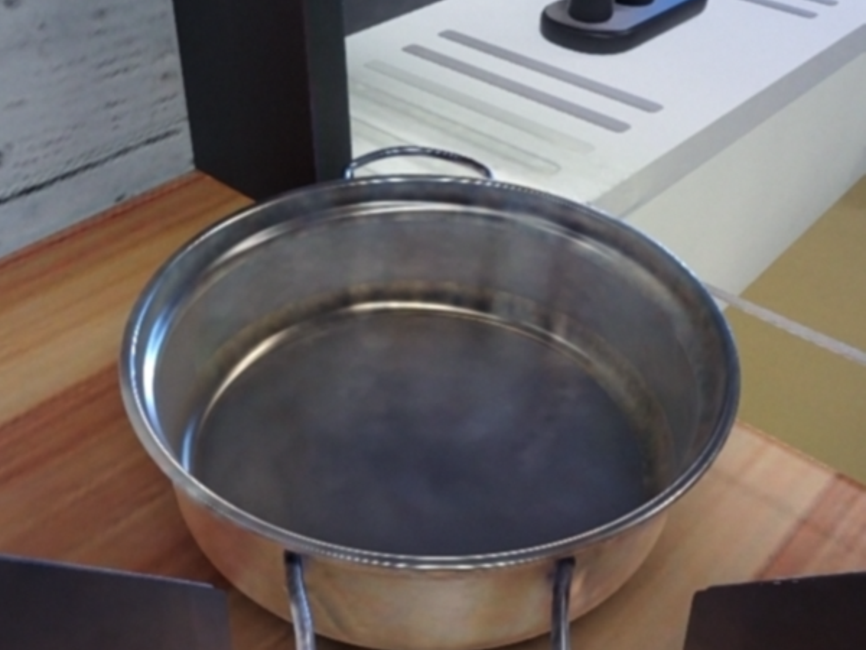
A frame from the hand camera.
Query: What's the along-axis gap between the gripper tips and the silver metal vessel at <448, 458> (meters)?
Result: 0.063 m
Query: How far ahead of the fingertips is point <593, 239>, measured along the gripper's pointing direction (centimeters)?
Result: 9.2 cm
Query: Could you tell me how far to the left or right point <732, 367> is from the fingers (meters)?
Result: 0.044 m to the right
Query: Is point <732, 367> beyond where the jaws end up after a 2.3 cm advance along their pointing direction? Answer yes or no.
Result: Yes
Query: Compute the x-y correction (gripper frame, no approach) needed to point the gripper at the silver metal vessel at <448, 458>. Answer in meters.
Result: 0.002 m to the right, then 0.019 m down
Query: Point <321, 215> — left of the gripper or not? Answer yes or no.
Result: Yes
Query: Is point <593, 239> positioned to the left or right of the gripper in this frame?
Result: Right
